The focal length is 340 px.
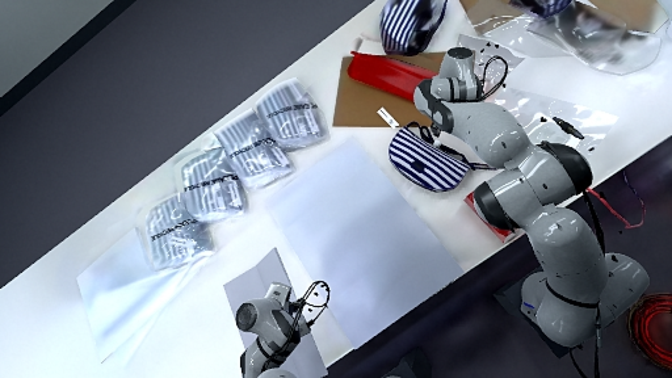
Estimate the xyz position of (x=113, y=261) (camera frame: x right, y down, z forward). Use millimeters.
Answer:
(-1040, 341, 1579)

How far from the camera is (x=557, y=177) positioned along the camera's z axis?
0.630 m

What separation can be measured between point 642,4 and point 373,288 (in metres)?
1.431

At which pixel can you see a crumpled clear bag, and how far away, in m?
(607, 55), 1.205 m

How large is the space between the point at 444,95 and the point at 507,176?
0.351 meters

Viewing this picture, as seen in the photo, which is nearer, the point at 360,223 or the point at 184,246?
the point at 360,223

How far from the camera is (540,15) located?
1.321 m

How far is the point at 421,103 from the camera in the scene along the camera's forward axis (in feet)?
3.099

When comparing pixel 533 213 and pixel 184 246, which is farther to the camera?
pixel 184 246

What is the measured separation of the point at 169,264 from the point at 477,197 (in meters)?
1.303

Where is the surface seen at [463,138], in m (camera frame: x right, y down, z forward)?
(0.300, -0.118, 0.791)

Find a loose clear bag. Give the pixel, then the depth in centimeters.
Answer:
(496, 22), 136.3 centimeters

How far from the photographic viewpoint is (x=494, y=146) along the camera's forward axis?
2.201 ft

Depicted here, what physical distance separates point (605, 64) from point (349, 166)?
0.991m

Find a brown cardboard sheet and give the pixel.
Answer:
[361, 101]

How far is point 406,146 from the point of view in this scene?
1.281 m

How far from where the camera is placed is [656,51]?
1179 mm

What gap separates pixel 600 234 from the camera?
68.5cm

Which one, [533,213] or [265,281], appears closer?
[533,213]

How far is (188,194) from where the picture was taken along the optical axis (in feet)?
4.901
